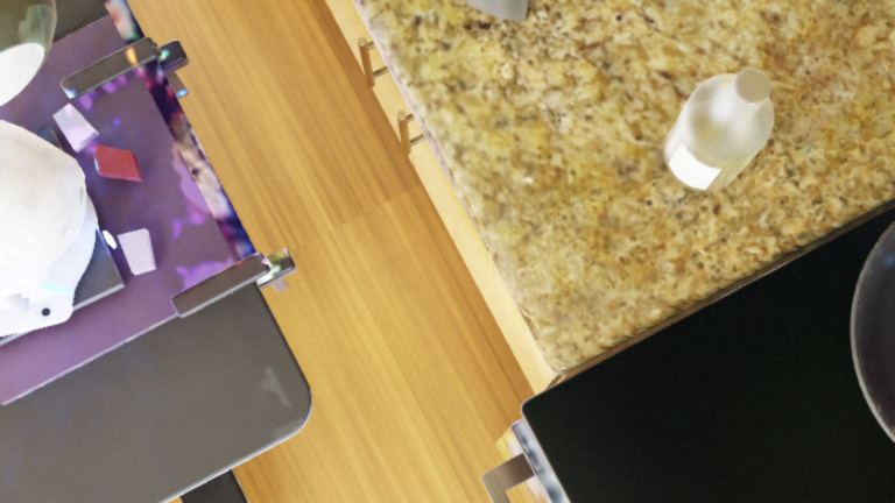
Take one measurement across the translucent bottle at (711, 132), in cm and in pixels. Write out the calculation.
Real span ≈ 7.3 cm
Endpoints: (681, 111), (751, 159)
Span in pixels = √((751 − 681)² + (159 − 111)²) = 85 px
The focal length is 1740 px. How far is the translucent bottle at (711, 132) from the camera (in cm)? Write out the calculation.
Distance from the camera = focal length × real span / span in pixels = 1740 × 7.3 / 85 = 149.4 cm
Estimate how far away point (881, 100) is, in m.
1.654
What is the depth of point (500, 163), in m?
1.647
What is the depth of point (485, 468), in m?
2.481
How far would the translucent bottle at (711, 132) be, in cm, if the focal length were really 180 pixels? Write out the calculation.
Distance from the camera = focal length × real span / span in pixels = 180 × 7.3 / 85 = 15.5 cm
